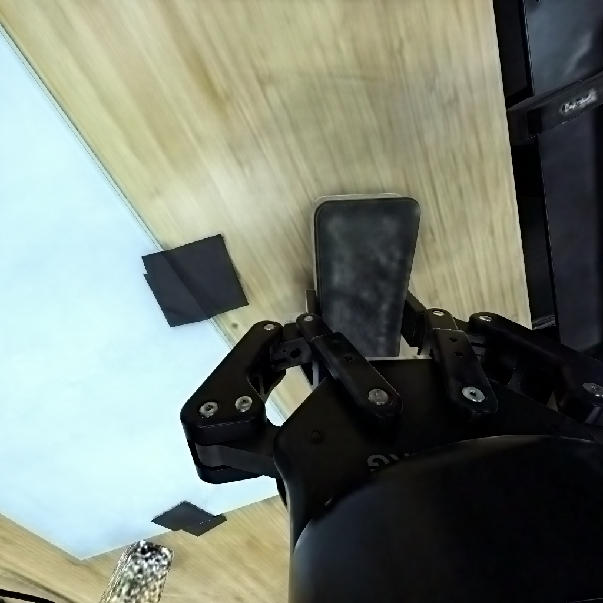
Is the point at (73, 496) more distant from the camera than 10cm? Answer in JSON.

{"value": true}

Where along the depth axis is the black tape at (185, 280), counting from the camera (centimetres)? Answer in JSON.

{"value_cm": 16.3}

distance camera the point at (73, 223)
Measure in centimetres. Answer in JSON.

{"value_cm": 14.8}

is the camera less than 60cm away from the tall speckled block at (127, 585)
Answer in JSON.

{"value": true}

